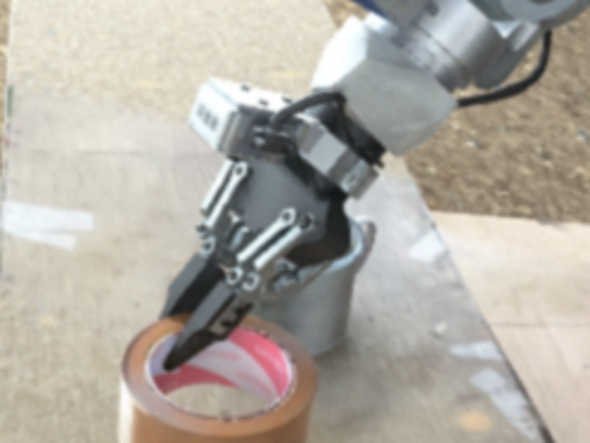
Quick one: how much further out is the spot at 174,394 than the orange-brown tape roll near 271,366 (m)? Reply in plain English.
The depth offset of the spot at 174,394 relative to the orange-brown tape roll near 271,366 is 0.120 meters.
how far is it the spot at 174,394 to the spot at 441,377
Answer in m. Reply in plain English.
In the real scene, the spot at 174,394 and the spot at 441,377 are separated by 0.188 meters, point to point.
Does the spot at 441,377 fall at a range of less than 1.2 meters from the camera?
Yep
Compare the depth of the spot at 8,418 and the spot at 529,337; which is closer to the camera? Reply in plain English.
Of the two, the spot at 8,418 and the spot at 529,337, the one nearest the camera is the spot at 8,418.
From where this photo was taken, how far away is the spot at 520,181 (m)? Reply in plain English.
From the viewpoint of this photo, the spot at 520,181 is 1.654 meters away.
